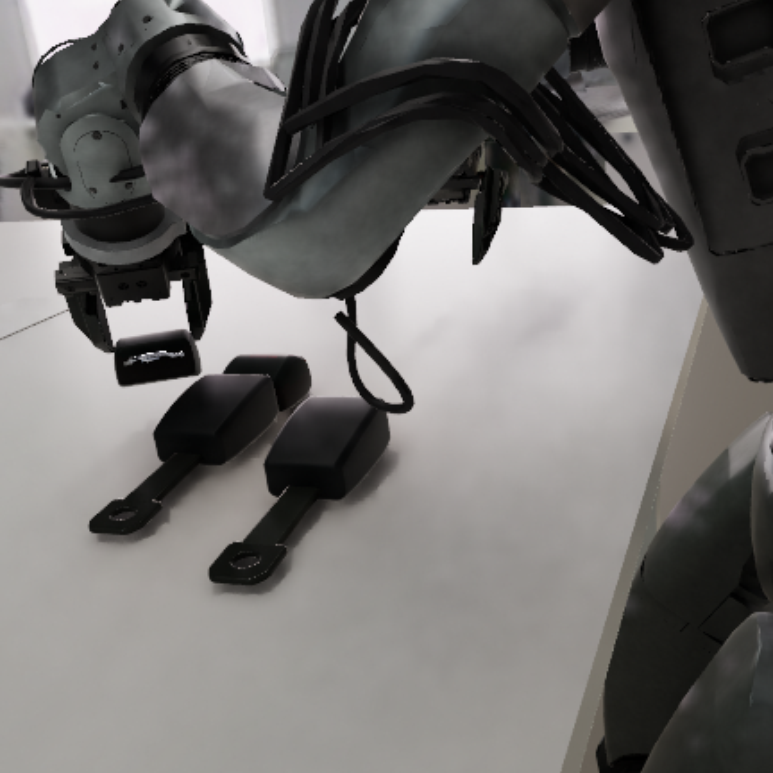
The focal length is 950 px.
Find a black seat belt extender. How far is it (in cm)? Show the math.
Pixel: (178, 349)
Opposite edges: (114, 364), (198, 350)
Size in the image = sqrt((198 - 114)**2 + (364 - 350)**2) = 85 px
Real size ~ 5.0 cm
Depth = focal length * real size / size in the image = 950 * 5.0 / 85 = 55.9 cm
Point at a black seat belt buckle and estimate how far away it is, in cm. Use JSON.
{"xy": [315, 450], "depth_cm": 49.7}
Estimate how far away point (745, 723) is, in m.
0.434
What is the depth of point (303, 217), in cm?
33.2
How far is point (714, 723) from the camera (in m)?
0.450
